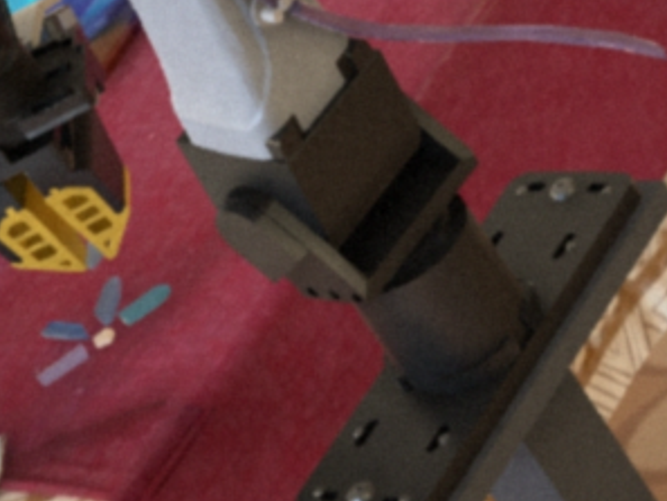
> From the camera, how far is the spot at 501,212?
Estimated at 1.40 meters.
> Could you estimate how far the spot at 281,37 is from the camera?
The spot at 281,37 sits about 1.24 meters away.
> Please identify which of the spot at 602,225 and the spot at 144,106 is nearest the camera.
The spot at 602,225, I think.
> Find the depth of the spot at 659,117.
1.67 meters or so.
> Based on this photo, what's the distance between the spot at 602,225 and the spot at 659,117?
The distance is about 0.33 meters.
